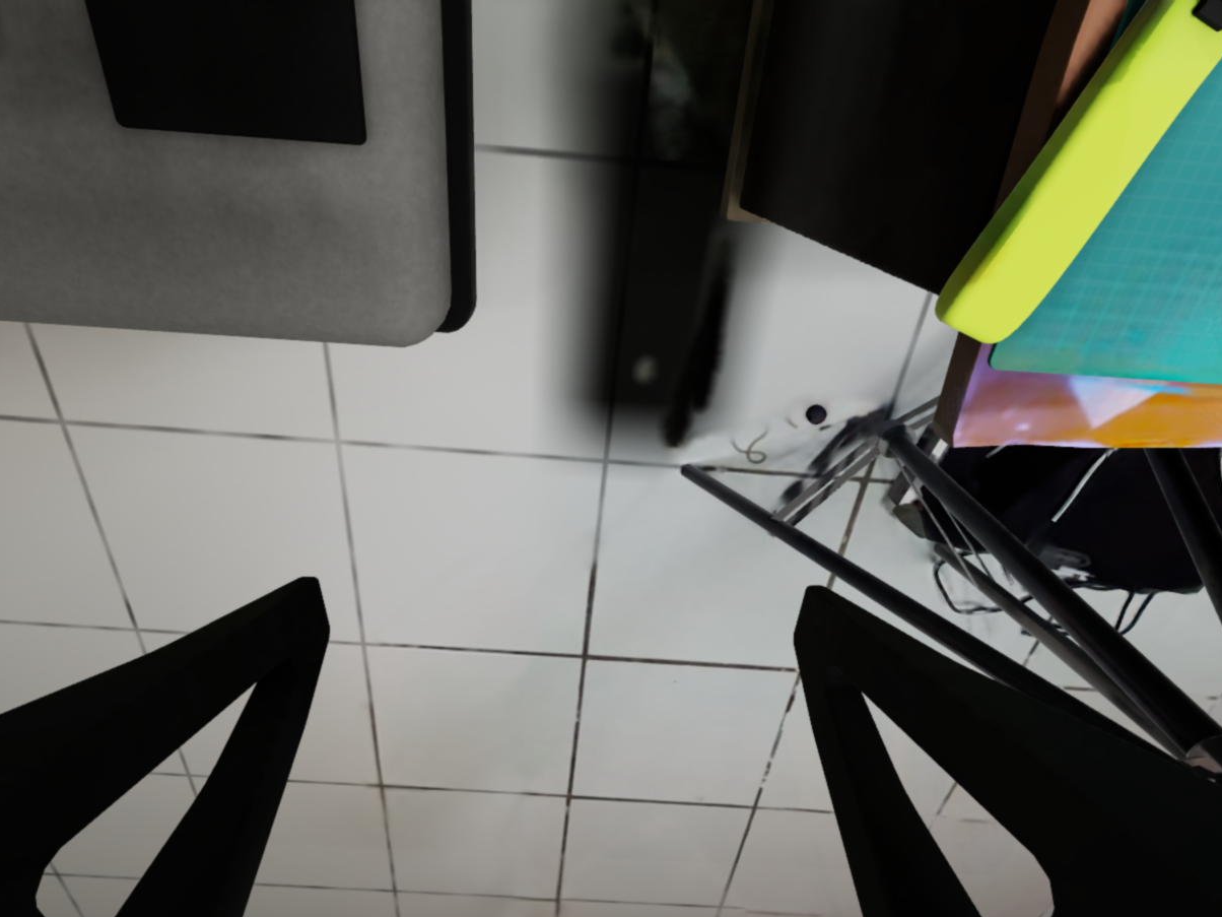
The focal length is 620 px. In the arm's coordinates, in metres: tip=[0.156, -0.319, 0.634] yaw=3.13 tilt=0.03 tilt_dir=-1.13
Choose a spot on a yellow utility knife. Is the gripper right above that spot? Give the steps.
Yellow utility knife: at (1117, 116)
Going straight down, the gripper lands at: (582, 234)
Gap right in the image ~ 0.146 m
Gap up in the image ~ 0.087 m
Image right, in the arm's axes = (cos(yaw), sin(yaw)) = (cos(3.13), sin(3.13)) = (-1.000, 0.012)
Image up, in the arm's axes = (-sin(yaw), cos(yaw)) = (-0.012, -1.000)
Move = gap right * image right + gap up * image up = 0.146 * (-1.000, 0.012) + 0.087 * (-0.012, -1.000) = (-0.147, -0.085) m
Target = tip + move = (0.156, -0.319) + (-0.147, -0.085) = (0.009, -0.404) m
Distance to move = sqrt((-0.147)**2 + (-0.085)**2) = 0.170 m
Lined up (within 0.02 m)? 0.170 >= 0.02, so no
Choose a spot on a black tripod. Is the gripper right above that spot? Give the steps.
Black tripod: at (1137, 674)
Going straight down, the gripper lands at: (582, 234)
Gap right in the image ~ 0.315 m
Gap up in the image ~ -0.171 m
Image right, in the arm's axes = (cos(yaw), sin(yaw)) = (cos(3.13), sin(3.13)) = (-1.000, 0.012)
Image up, in the arm's axes = (-sin(yaw), cos(yaw)) = (-0.012, -1.000)
Move = gap right * image right + gap up * image up = 0.315 * (-1.000, 0.012) + (-0.171) * (-0.012, -1.000) = (-0.313, 0.175) m
Target = tip + move = (0.156, -0.319) + (-0.313, 0.175) = (-0.157, -0.144) m
Distance to move = sqrt((-0.313)**2 + 0.175**2) = 0.359 m
Lined up (within 0.02 m)? 0.359 >= 0.02, so no
